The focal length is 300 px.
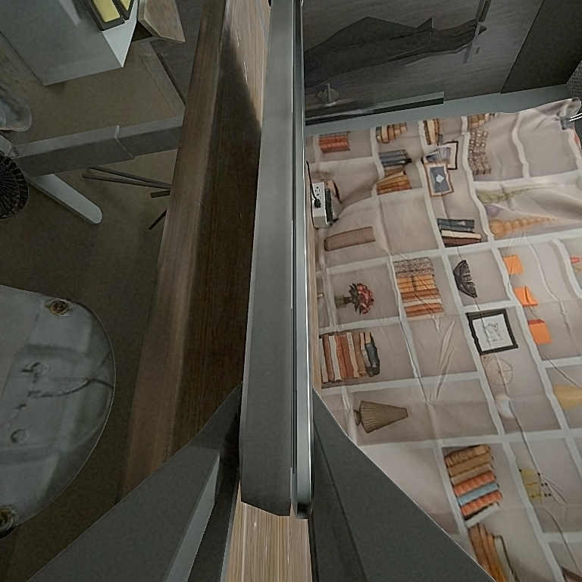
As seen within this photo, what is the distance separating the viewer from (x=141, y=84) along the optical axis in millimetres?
1567

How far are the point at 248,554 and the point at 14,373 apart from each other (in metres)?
0.85

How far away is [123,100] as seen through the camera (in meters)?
1.42

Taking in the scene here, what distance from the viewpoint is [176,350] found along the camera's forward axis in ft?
0.51

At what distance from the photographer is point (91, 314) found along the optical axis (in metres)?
0.89

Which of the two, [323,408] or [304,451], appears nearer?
[304,451]

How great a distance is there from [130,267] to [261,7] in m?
1.21

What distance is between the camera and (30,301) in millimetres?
788

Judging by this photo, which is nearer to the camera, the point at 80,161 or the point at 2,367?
the point at 2,367

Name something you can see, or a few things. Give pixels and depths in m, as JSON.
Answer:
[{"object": "laptop", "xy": [276, 443], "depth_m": 0.064}]

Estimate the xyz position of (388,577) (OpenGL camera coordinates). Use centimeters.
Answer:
(1.3, -3.8, -4.0)

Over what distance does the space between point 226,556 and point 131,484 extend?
0.08 metres

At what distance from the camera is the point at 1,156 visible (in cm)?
81.6

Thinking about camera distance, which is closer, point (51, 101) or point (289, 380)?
point (289, 380)

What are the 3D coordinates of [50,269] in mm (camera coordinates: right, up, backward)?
(-800, 72, -996)

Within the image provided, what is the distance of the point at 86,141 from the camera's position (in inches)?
32.05

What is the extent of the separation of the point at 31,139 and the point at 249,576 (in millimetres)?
1306

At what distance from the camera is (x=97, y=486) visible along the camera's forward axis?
110.6cm
